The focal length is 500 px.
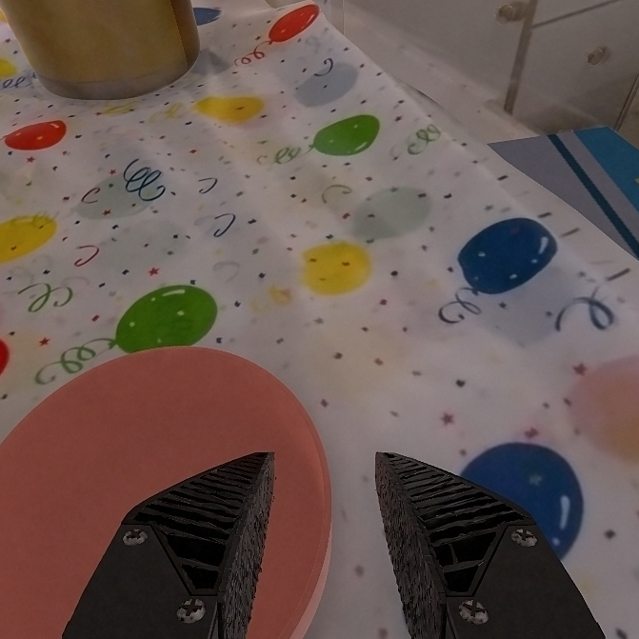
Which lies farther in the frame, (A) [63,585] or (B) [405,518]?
(A) [63,585]

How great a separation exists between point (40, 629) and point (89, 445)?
59 millimetres

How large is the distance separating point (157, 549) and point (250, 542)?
0.077 ft

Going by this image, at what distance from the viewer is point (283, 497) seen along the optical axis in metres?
0.19

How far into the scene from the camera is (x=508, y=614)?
8.4cm

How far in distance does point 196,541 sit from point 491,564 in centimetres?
5.8

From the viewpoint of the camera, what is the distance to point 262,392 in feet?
0.59

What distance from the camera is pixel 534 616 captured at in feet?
0.27

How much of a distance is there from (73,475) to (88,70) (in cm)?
30.1

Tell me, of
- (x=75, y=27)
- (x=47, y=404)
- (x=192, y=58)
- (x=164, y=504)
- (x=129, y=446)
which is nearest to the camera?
(x=164, y=504)

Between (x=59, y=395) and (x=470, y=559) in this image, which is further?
(x=59, y=395)

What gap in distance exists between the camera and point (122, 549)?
0.10m

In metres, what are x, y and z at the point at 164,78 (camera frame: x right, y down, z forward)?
(-0.121, -0.187, 0.380)

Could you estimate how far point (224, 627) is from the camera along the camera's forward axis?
8.8cm

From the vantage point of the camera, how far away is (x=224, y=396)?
7.75 inches

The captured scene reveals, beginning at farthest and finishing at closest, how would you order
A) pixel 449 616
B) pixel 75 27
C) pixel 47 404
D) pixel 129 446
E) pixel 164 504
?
1. pixel 75 27
2. pixel 129 446
3. pixel 47 404
4. pixel 164 504
5. pixel 449 616

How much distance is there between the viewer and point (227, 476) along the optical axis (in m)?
0.13

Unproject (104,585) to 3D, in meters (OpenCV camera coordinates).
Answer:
(-0.038, 0.047, 0.090)

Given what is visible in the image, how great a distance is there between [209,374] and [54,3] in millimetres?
296

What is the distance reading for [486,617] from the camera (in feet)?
0.27

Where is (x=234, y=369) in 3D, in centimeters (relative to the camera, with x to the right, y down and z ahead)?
(-3.0, 1.7, 17.6)

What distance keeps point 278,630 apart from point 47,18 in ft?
1.26

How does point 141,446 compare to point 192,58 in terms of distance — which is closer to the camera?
point 141,446
